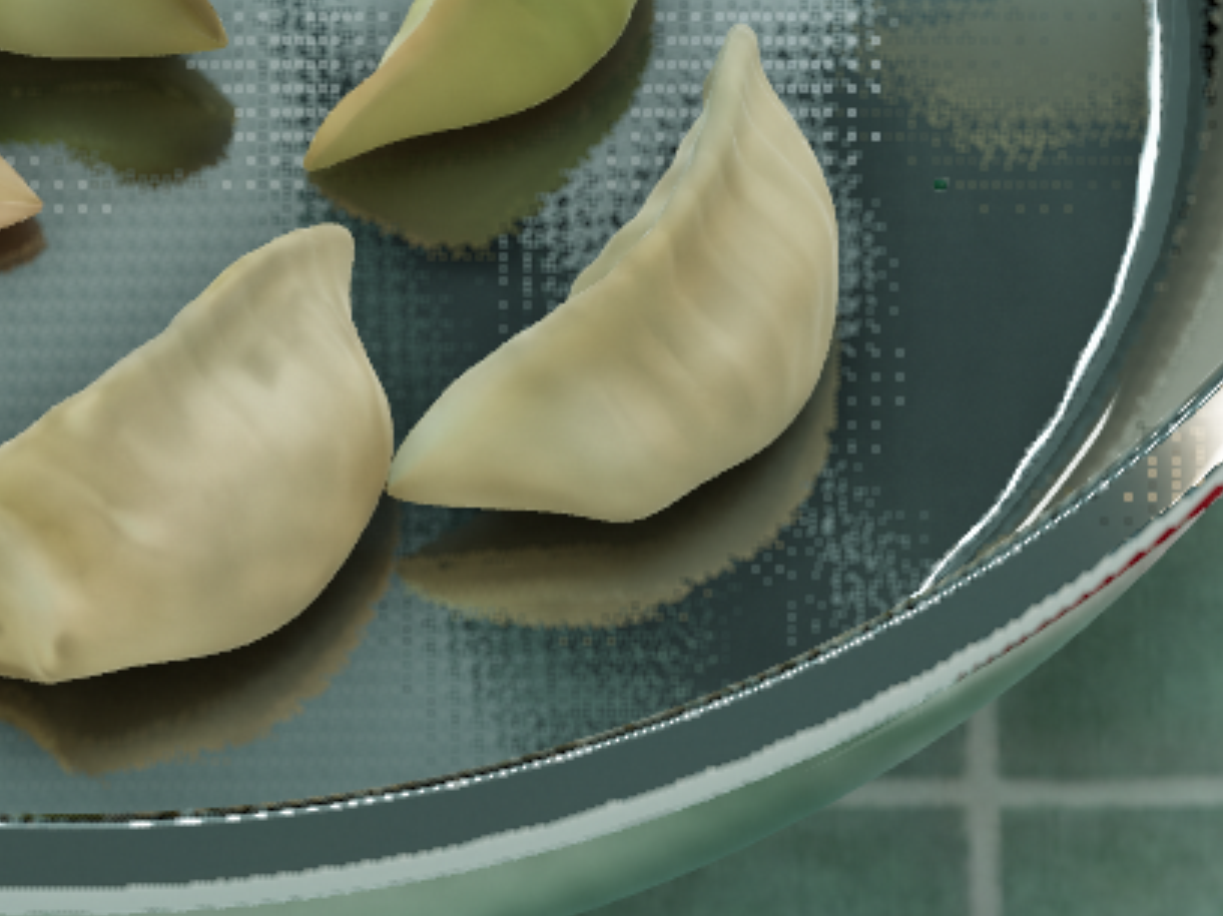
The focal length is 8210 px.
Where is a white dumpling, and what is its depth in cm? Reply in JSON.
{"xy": [713, 373], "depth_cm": 77.4}
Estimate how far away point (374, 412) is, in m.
0.78
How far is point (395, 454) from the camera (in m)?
0.79
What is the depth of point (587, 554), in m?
0.78
